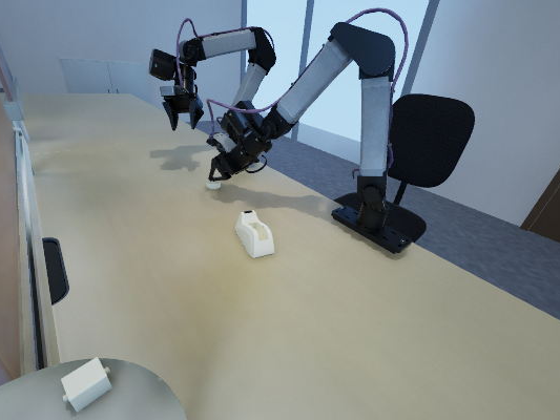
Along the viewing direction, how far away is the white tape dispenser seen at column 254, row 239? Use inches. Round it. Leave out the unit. 21
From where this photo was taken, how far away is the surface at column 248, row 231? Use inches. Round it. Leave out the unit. 22
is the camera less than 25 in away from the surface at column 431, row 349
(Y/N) Y
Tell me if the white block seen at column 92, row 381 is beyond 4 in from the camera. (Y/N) Y
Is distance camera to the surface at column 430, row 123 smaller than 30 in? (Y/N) N
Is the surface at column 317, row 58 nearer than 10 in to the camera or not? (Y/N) N
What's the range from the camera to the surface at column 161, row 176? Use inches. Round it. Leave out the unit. 34
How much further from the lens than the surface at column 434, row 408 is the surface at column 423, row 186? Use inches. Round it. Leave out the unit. 39
